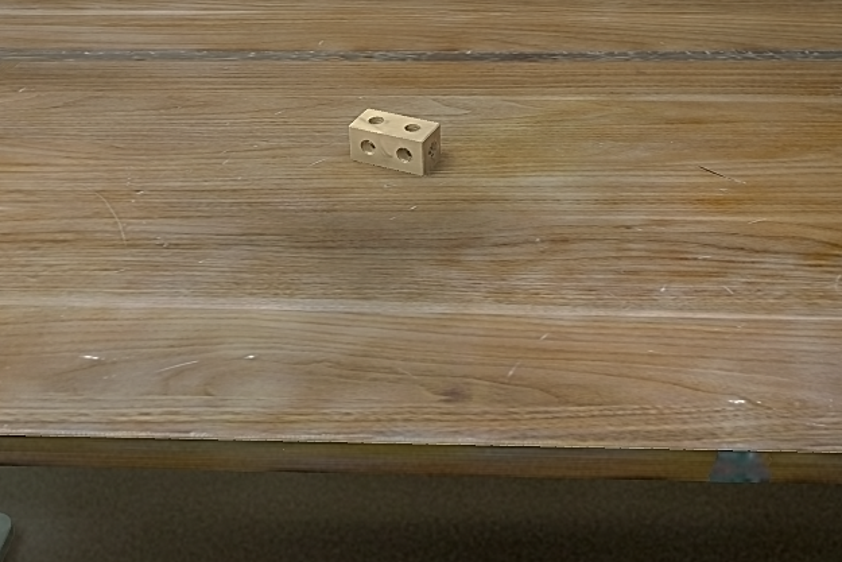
### How much jaw opening does the wooden block at (376, 128) require, in centimeters? Answer in a sentence.
The real width of the wooden block at (376, 128) is roughly 4.1 cm.

### What is the length of the wooden block at (376, 128) at its widest or tallest, whichever is longer, in centimeters? Answer in a sentence.
The actual length of the wooden block at (376, 128) is close to 6.8 cm.

### What's the camera depth reading for the wooden block at (376, 128), in centimeters? Answer in a sentence.
Seen from the camera, the wooden block at (376, 128) lies at a depth of 82.8 cm.

